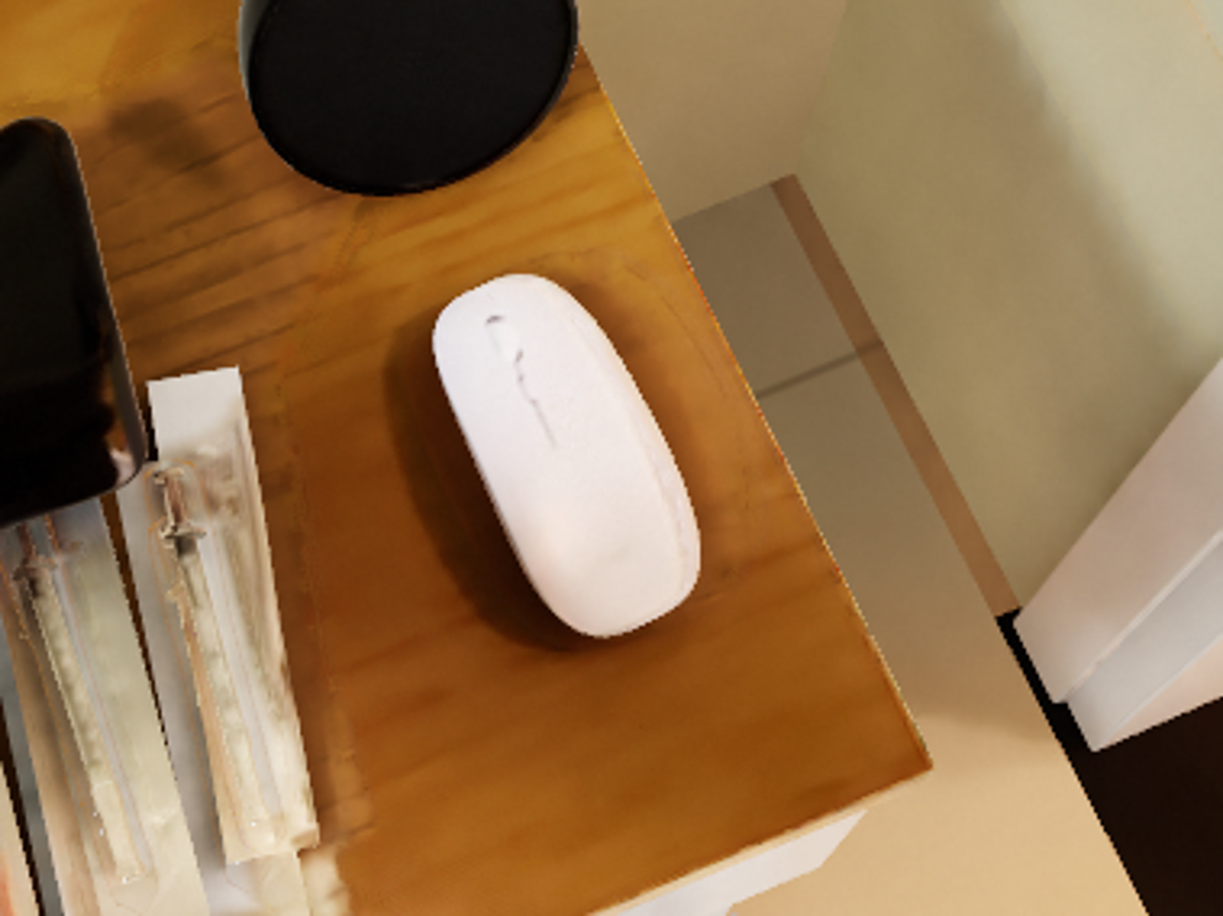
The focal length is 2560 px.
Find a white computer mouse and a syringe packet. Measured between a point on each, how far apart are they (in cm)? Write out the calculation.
White computer mouse: pixel (559, 466), depth: about 73.9 cm
Syringe packet: pixel (201, 527), depth: about 73.4 cm
Gap across the image: about 10.4 cm
Depth gap = 73.9 - 73.4 = 0.5 cm
Straight-line distance = sqrt(gap across the image^2 + depth gap^2) = sqrt(10.4^2 + 0.5^2) = 10.4 cm
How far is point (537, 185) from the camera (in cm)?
80.2
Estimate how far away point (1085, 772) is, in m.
1.659
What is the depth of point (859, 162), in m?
1.654
